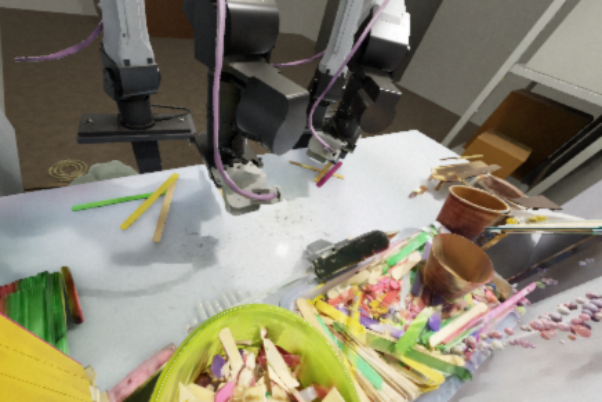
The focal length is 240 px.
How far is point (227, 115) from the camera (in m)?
0.283
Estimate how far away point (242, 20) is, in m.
0.212
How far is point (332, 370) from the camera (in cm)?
20.5
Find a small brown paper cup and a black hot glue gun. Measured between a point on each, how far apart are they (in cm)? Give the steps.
Small brown paper cup: at (461, 271), depth ≈ 32.4 cm
Black hot glue gun: at (344, 253), depth ≈ 27.3 cm
Offset in the image plane ≈ 17.9 cm
Depth offset = 32.4 - 27.3 = 5.1 cm
Total distance = sqrt(offset in the image plane^2 + depth offset^2) = sqrt(17.9^2 + 5.1^2) = 18.6 cm
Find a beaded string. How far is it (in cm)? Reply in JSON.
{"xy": [599, 305], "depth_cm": 16.7}
